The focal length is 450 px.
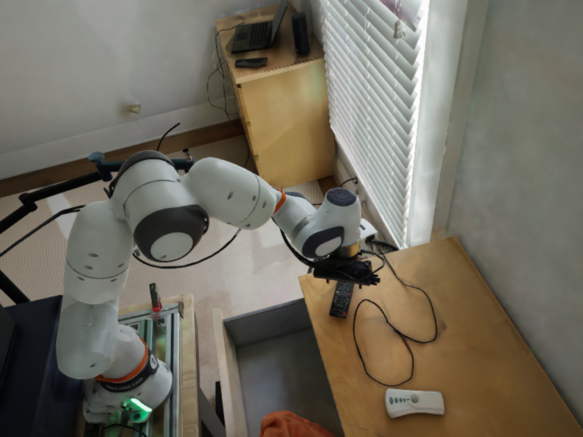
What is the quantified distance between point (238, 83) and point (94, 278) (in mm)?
1620

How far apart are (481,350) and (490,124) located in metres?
0.556

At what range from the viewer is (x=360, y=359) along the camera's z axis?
1.150m

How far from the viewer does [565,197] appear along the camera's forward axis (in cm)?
87.1

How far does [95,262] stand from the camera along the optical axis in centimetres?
75.6

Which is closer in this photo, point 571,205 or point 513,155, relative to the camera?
point 571,205

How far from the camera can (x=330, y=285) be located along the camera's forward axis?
1.316m

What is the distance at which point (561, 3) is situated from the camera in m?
0.754

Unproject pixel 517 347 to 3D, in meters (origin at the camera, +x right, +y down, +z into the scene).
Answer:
(0.562, 0.320, 1.123)

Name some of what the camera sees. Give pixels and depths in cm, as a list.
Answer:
- white remote control (405, 401): 103.2 cm
- laptop (256, 40): 242.4 cm
- black remote control (344, 289): 127.1 cm
- black cylinder (300, 19): 215.4 cm

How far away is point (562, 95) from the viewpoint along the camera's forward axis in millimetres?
806

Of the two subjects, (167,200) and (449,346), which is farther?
(449,346)

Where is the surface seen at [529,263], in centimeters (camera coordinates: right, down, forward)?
(55.2, 10.5, 104.6)

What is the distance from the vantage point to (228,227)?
2576 mm

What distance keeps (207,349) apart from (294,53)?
151.3 centimetres

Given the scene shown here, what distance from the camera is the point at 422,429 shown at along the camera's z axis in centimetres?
102.0

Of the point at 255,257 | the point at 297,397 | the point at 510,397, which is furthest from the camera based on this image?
the point at 255,257

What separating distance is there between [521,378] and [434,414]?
9.00 inches
